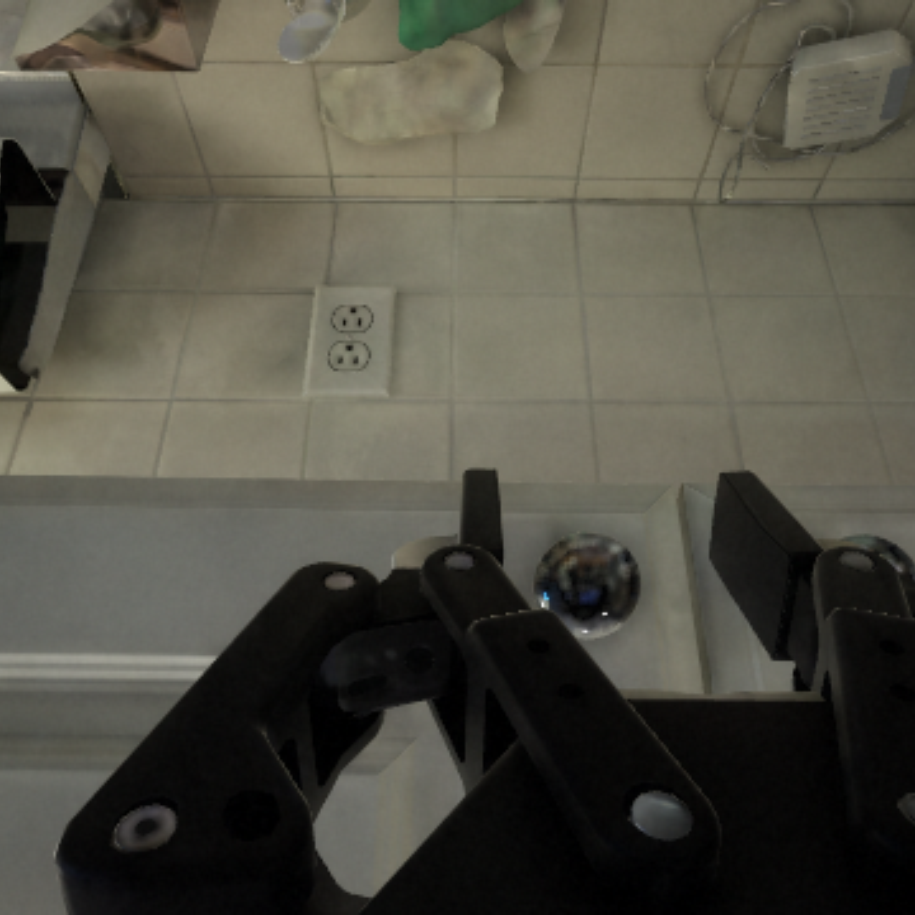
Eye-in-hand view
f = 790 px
The gripper is lined up with the spot at pixel (260, 529) once it moves 91 millimeters left and 36 millimeters down.
To point right at the spot at pixel (151, 707), the image-frame shift for the gripper is down.
Measured along the approach axis, the fingertips are short of the spot at pixel (151, 707) by 19 millimeters.
The axial distance from the jaws to the spot at pixel (260, 529) is 58 millimeters.
To be in line with the spot at pixel (151, 707), the fingertips should slide 115 millimeters left.
